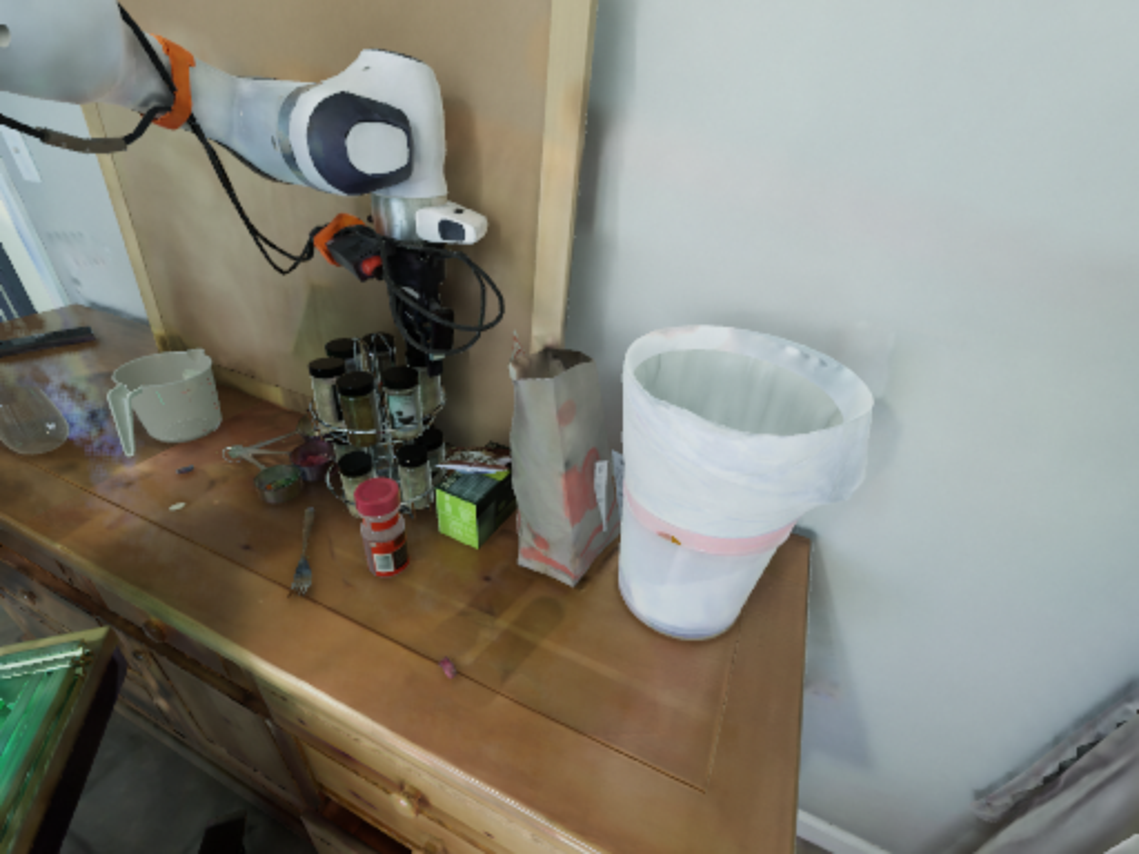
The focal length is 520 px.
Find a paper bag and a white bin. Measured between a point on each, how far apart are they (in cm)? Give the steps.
Paper bag: pixel (557, 532), depth ≈ 64.6 cm
White bin: pixel (690, 541), depth ≈ 52.5 cm
Offset in the image plane ≈ 14.0 cm
Depth offset = 64.6 - 52.5 = 12.1 cm
Total distance = √(offset in the image plane² + depth offset²) = √(14.0² + 12.1²) = 18.5 cm
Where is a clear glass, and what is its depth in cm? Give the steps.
Location: (30, 425)
Edge pixels: (34, 386), (34, 453)
Size in the image = 453 - 386 = 67 px
Physical size ≈ 10.9 cm
Depth = focal length · physical size / size in the image = 520 · 10.9 / 67 = 84.6 cm
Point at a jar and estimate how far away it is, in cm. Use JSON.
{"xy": [363, 419], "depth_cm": 64.7}
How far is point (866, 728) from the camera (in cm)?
97.9
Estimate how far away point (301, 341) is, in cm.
89.6
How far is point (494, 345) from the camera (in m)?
0.735
